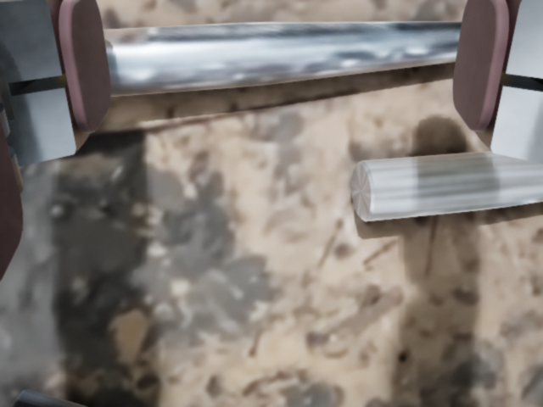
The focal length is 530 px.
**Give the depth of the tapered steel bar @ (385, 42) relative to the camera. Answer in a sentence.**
It's roughly 17.7 centimeters from the lens.

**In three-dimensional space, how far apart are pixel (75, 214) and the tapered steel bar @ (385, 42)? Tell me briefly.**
12.0 centimeters or so.

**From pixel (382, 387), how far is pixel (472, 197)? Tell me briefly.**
approx 8.0 centimeters

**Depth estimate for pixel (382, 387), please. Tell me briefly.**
Close to 20.1 centimeters.

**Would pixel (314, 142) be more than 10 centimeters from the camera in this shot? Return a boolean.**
true

